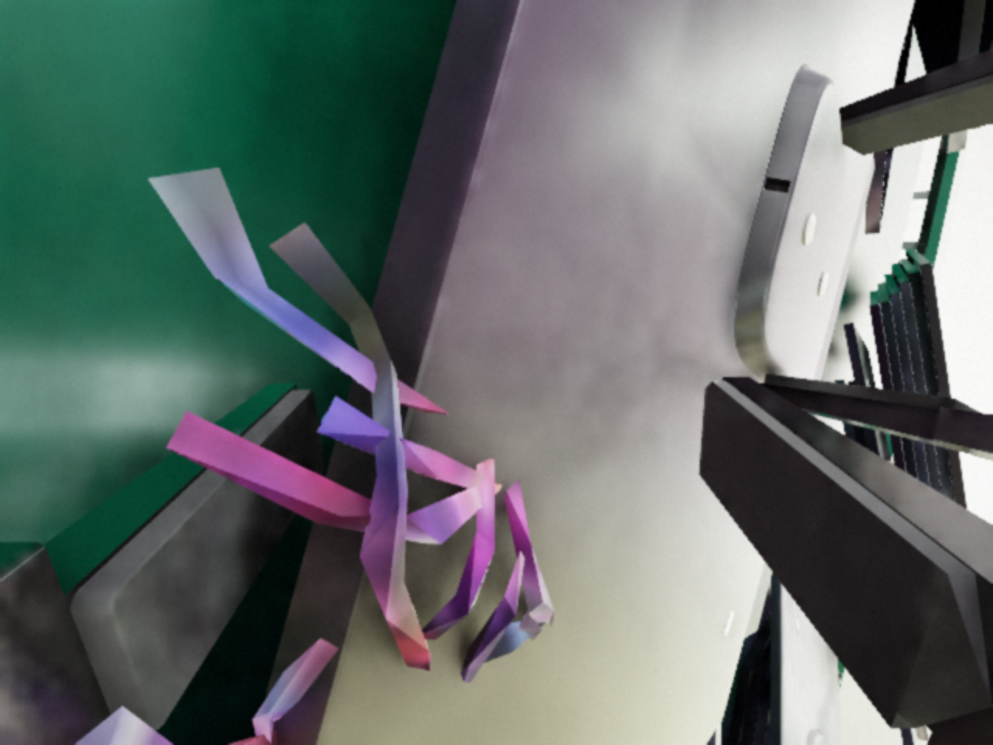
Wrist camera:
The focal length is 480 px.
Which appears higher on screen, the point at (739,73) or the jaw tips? the point at (739,73)
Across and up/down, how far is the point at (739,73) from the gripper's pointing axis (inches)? right by 1.6, then up by 2.1
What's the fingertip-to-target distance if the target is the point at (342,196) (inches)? 2.3
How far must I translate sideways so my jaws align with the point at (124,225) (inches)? left by 2.3
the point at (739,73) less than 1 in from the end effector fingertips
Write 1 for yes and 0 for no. 0
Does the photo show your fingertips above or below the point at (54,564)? above
